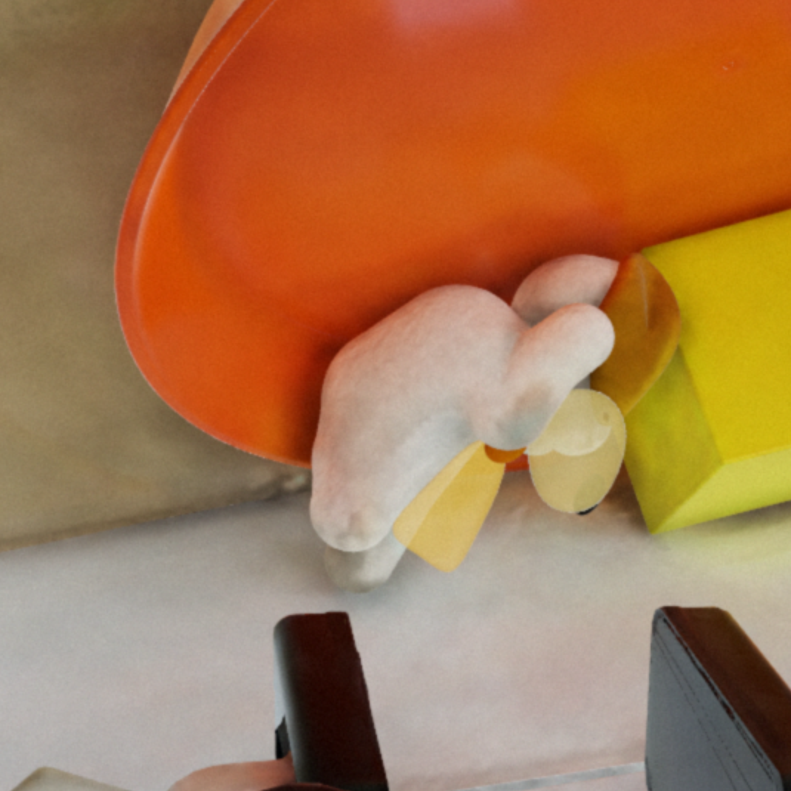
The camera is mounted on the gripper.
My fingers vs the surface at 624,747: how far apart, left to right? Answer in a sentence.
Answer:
To be in line with the surface at 624,747, the fingertips should slide 0.030 meters right.
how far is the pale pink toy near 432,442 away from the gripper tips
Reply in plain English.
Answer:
Distance from the fingertips to the pale pink toy near 432,442: 0.092 meters.
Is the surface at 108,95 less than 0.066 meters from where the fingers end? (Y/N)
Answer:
N
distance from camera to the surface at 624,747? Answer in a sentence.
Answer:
The depth of the surface at 624,747 is 0.230 meters.
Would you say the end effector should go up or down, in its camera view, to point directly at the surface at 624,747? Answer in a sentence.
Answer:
To line up on the surface at 624,747, the camera view shows the gripper should go down.
